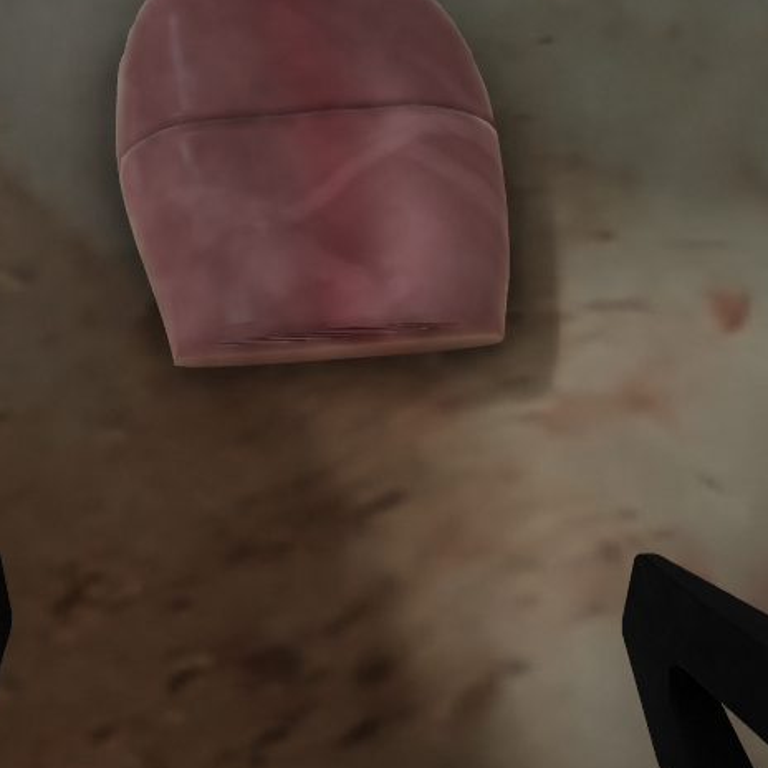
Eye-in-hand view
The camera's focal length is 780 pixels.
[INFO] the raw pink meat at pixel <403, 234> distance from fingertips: 2.9 in
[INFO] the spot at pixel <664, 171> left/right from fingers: Right: 3.3 in
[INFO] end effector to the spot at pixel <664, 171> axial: 4.1 in
